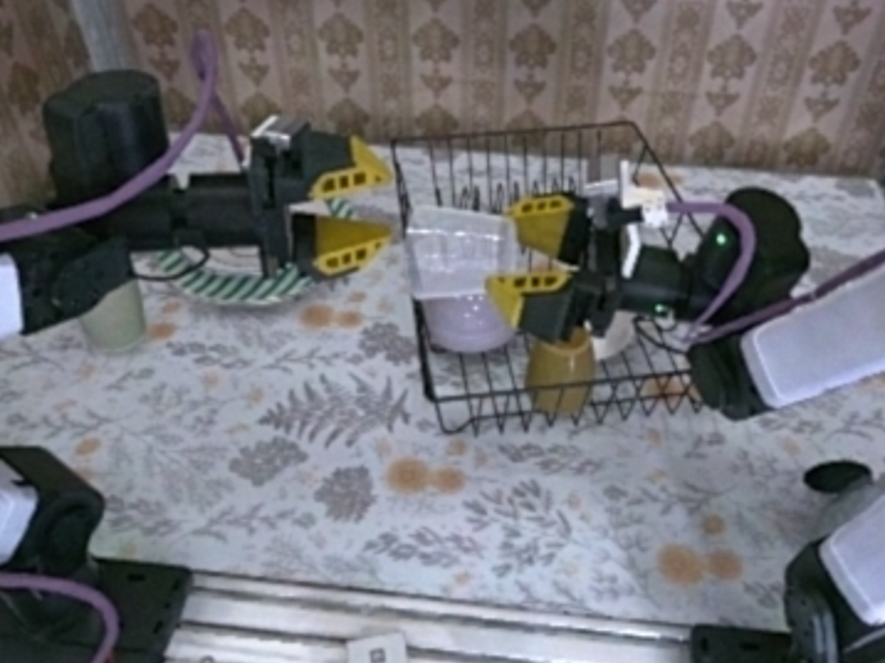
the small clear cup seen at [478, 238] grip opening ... 9.0 cm
